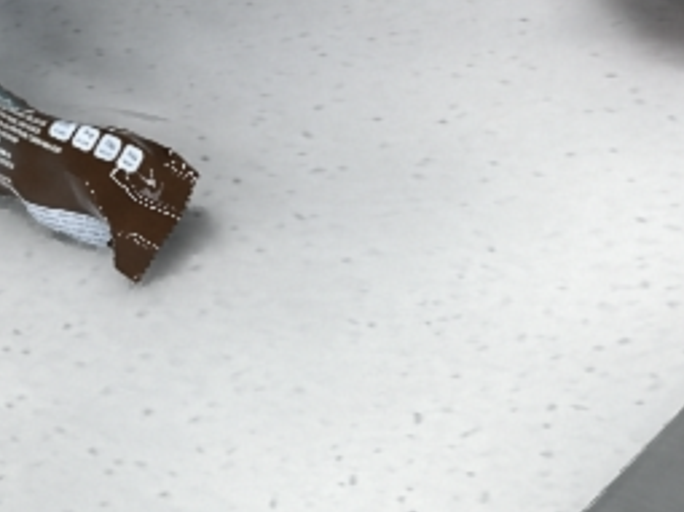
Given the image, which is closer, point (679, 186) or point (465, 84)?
point (679, 186)

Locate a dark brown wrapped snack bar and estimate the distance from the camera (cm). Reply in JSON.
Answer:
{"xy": [65, 170], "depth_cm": 75.6}

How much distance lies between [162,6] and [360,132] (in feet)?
0.370

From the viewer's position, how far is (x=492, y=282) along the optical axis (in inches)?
28.84

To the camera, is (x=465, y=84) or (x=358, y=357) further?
(x=465, y=84)

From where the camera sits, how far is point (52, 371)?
2.379ft

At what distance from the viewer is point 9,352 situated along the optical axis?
73.5 cm

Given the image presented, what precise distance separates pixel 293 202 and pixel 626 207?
102 mm

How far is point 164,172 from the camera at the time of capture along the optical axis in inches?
29.40

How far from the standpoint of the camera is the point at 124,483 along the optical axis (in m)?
0.683

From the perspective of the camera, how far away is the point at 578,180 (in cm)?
76.7

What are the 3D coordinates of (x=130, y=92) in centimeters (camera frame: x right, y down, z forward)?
(-7.0, -5.4, 83.7)

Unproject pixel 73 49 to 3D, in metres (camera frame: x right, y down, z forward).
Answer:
(-0.091, -0.070, 0.863)

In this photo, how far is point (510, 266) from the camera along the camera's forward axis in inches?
29.03

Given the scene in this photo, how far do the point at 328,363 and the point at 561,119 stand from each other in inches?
5.16

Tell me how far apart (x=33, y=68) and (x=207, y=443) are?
21.2 cm

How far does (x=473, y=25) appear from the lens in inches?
33.23
